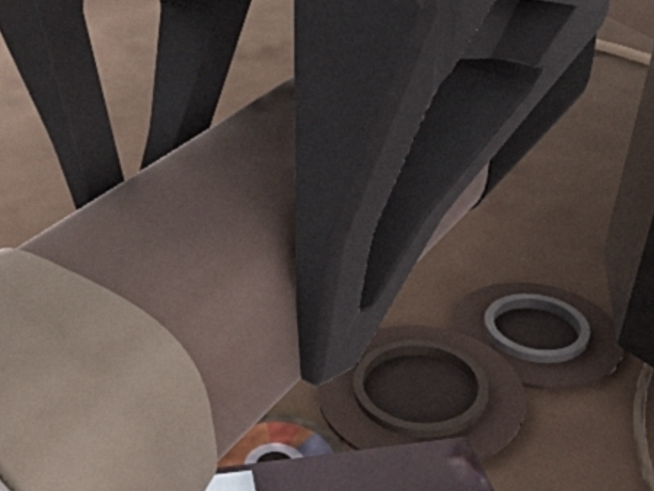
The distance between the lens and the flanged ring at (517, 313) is 52.6cm.
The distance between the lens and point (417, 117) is 11.9cm.
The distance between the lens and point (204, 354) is 12.8cm.
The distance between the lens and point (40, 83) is 15.4cm.
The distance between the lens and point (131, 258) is 13.7cm.
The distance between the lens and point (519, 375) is 47.6cm.
